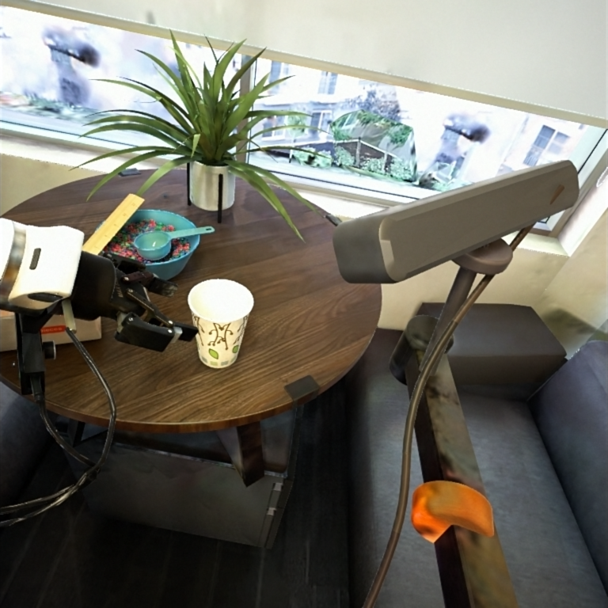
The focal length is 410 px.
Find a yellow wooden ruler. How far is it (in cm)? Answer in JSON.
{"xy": [104, 231], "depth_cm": 67.9}
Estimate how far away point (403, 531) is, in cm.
113.1
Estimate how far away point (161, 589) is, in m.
1.254
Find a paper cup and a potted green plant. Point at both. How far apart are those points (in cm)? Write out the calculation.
Paper cup: at (226, 309), depth ~ 62.5 cm
Potted green plant: at (214, 145), depth ~ 81.5 cm
Offset across the image ~ 32.7 cm
Depth offset = 81.5 - 62.5 = 19.0 cm
Straight-line distance = sqrt(offset across the image**2 + depth offset**2) = sqrt(32.7**2 + 19.0**2) = 37.8 cm
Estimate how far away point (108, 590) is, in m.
1.230
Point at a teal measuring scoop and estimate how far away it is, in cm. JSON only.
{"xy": [147, 246], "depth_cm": 74.3}
